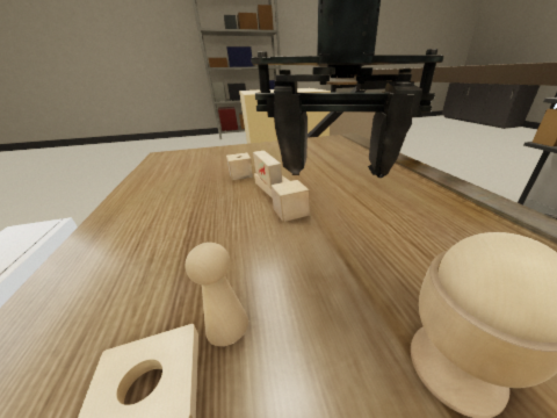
In this photo, of the square wooden block near (x=106, y=393) and the rectangular wooden block near (x=273, y=166), the more distant one is the rectangular wooden block.
The distance from the camera to the spot at pixel (x=389, y=153) is 0.129 metres.
Comparing the wooden cube near (x=298, y=201) and the spot at pixel (x=115, y=389), the smaller distance from the camera belongs to the spot at pixel (x=115, y=389).
The camera sees the spot at pixel (x=453, y=253) at a depth of 0.082 metres.
